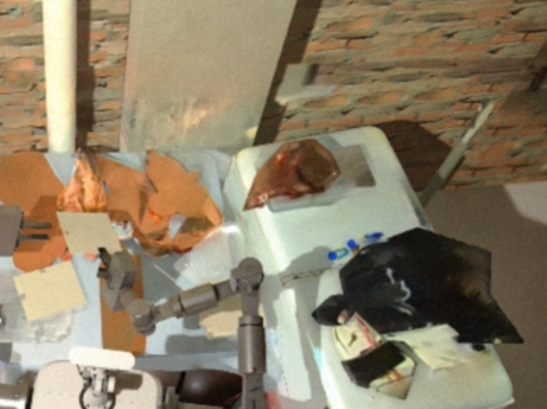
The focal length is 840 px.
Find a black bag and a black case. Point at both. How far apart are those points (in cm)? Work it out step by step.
Black bag: at (407, 265), depth ≈ 265.4 cm
Black case: at (366, 369), depth ≈ 248.3 cm
Offset in the image plane ≈ 34.6 cm
Depth offset = 265.4 - 248.3 = 17.1 cm
Total distance = √(offset in the image plane² + depth offset²) = √(34.6² + 17.1²) = 38.6 cm
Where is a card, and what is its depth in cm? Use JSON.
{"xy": [89, 227], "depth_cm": 260.2}
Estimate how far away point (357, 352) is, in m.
2.512
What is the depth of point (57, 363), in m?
2.124
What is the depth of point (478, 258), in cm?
269.1
